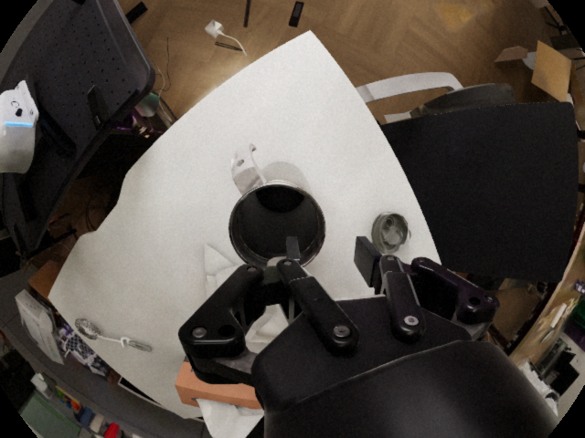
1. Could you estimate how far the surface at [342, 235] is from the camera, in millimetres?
450mm or so.
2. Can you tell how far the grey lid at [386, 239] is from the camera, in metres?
Its depth is about 0.434m.
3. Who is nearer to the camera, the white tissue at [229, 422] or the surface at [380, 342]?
The surface at [380, 342] is closest.
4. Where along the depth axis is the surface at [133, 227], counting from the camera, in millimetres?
Its depth is about 429mm.
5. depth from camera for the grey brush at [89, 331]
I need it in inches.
Close to 18.9in.
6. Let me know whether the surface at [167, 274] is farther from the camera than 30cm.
Yep.
